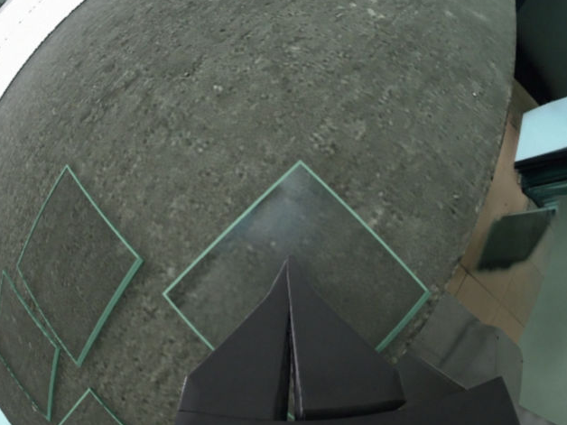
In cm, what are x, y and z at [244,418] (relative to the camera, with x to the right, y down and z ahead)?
(-0.7, 3.6, 3.3)

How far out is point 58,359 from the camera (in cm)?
10.7

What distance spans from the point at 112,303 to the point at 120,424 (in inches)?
3.54

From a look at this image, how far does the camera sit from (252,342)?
0.05m

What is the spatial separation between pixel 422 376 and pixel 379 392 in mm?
564

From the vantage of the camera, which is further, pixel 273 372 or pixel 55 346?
pixel 55 346

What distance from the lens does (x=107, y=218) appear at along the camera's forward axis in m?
0.12

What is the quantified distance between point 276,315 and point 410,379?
1.899 ft

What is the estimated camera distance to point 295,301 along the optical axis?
0.07 m

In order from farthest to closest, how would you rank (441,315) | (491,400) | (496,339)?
(441,315) > (496,339) > (491,400)

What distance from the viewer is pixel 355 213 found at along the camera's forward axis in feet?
0.40

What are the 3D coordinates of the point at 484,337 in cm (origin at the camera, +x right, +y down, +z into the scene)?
(51.8, 32.4, 44.7)

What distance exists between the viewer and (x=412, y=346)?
21.32 inches

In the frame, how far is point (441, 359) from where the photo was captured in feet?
1.74

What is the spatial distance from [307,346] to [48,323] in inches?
7.48

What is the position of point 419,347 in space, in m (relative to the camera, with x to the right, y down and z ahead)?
(0.363, 0.363, 0.540)

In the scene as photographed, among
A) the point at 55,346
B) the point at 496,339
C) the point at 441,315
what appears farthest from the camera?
the point at 441,315

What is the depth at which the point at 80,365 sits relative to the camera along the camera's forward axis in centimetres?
10.7

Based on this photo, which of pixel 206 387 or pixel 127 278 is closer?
pixel 206 387

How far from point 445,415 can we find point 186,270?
0.12 m

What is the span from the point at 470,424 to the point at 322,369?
34mm

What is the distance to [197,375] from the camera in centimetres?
4.1

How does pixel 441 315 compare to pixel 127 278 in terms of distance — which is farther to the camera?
pixel 441 315
